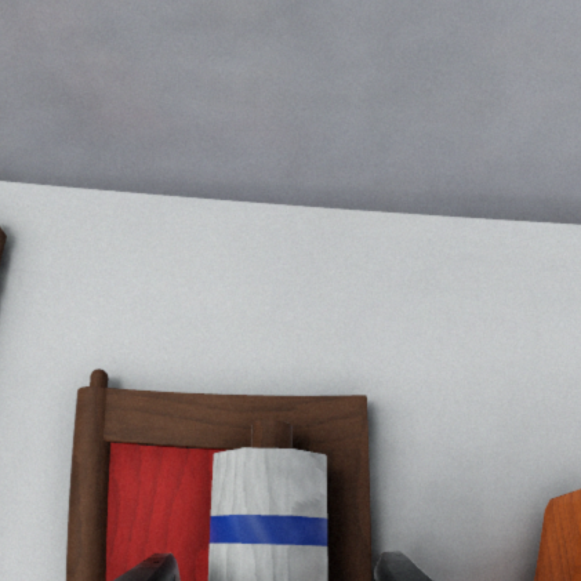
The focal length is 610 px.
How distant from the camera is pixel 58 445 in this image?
6.08 inches

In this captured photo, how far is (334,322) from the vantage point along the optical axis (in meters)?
0.167

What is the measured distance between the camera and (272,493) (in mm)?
118

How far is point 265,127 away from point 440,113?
0.047 meters

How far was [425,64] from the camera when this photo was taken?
0.435 ft

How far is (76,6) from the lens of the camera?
124 mm

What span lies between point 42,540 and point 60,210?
0.338 feet

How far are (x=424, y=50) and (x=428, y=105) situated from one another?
0.75 inches

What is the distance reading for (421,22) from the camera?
0.122 metres

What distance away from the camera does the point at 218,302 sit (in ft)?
0.562

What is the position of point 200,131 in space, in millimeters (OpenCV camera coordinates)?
(-25, -44, 163)

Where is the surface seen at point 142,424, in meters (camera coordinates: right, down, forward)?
(-0.036, 0.034, 0.147)

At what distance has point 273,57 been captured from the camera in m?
0.135

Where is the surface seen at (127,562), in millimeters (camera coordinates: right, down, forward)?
(-38, 66, 133)

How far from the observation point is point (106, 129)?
6.53 inches
